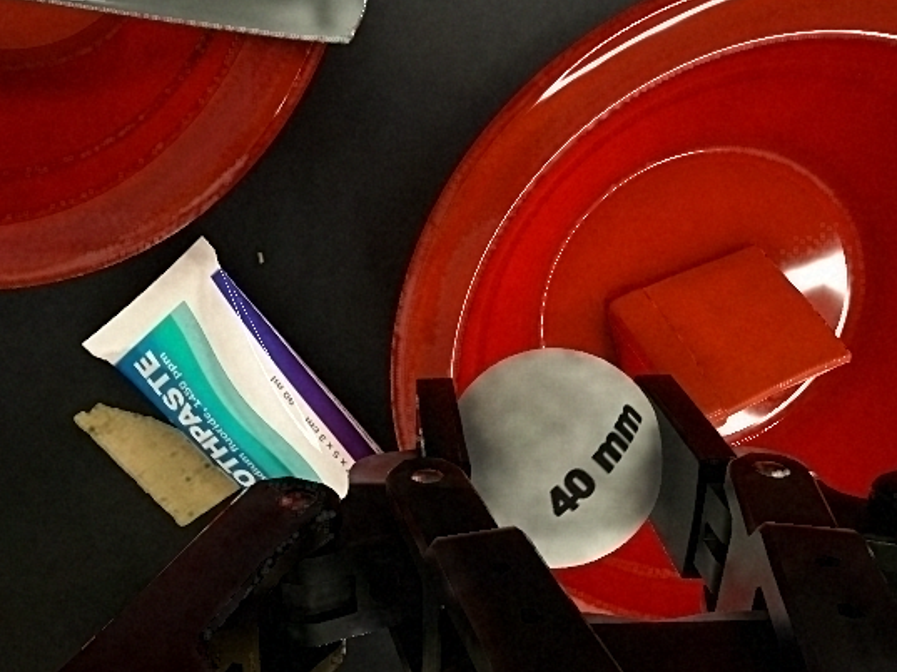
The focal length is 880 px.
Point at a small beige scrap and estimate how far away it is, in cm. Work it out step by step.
Position in the image: (131, 435)
Opposite edges: (103, 404), (212, 508)
Apparent size = sqrt((212 - 103)**2 + (508 - 404)**2) = 151 px
Actual size ~ 4.6 cm
Distance = focal length * actual size / apparent size = 880 * 4.6 / 151 = 26.8 cm
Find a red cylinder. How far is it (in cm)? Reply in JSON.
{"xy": [710, 340], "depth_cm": 23.1}
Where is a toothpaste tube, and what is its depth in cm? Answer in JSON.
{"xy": [239, 407], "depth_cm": 23.9}
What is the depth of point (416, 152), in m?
0.233
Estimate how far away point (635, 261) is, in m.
0.246
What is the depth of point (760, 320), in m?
0.228
